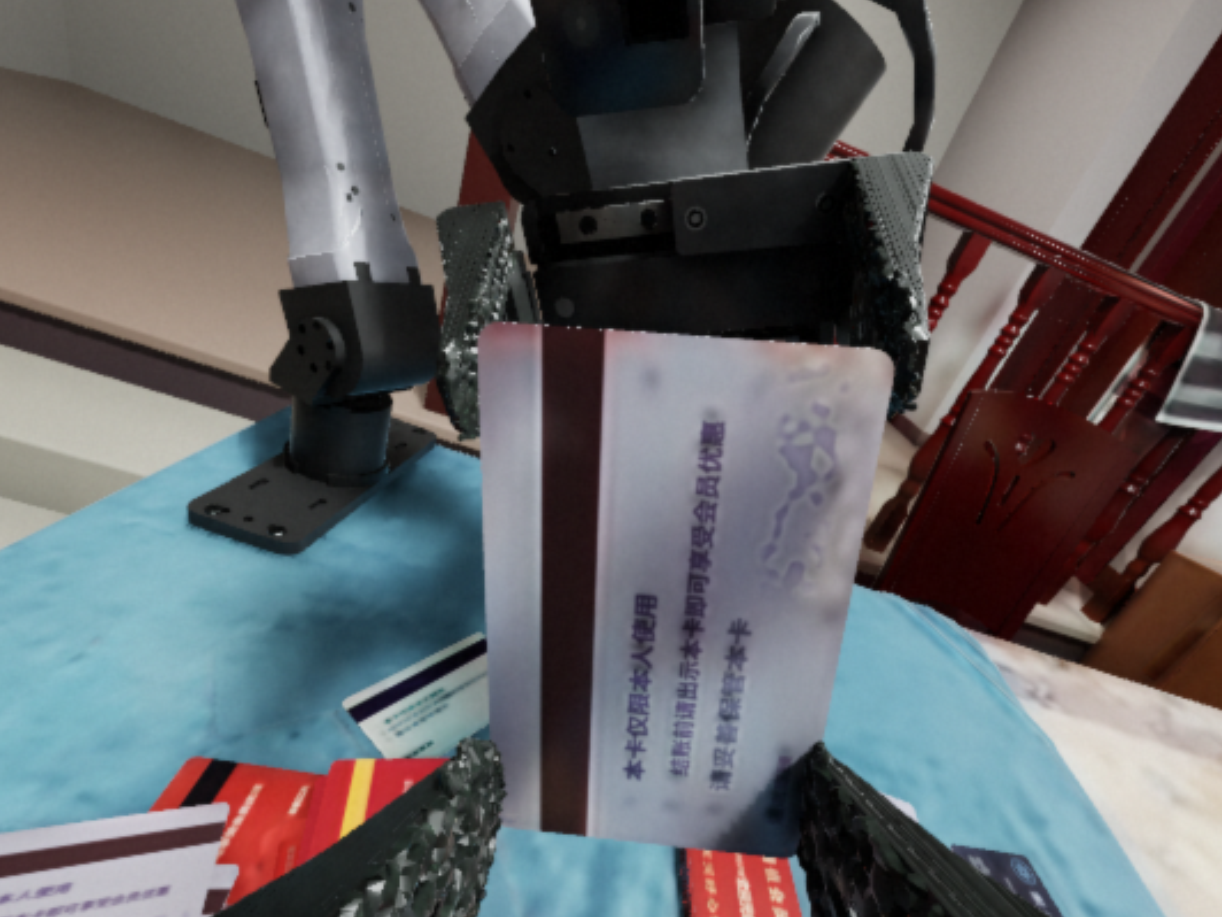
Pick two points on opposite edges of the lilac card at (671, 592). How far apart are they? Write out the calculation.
Physical span ≈ 5.4 cm
Opposite edges: (485, 579), (849, 605)
Apparent span = √((849 - 485)² + (605 - 579)²) = 365 px
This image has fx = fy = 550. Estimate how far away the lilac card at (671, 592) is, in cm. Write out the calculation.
Depth = focal length · physical span / apparent span = 550 · 5.4 / 365 = 8.1 cm
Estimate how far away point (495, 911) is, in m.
0.220
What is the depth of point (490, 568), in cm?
8.2
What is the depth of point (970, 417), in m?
1.058
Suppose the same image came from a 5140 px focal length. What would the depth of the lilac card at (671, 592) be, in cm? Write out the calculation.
Depth = focal length · physical span / apparent span = 5140 · 5.4 / 365 = 76.0 cm
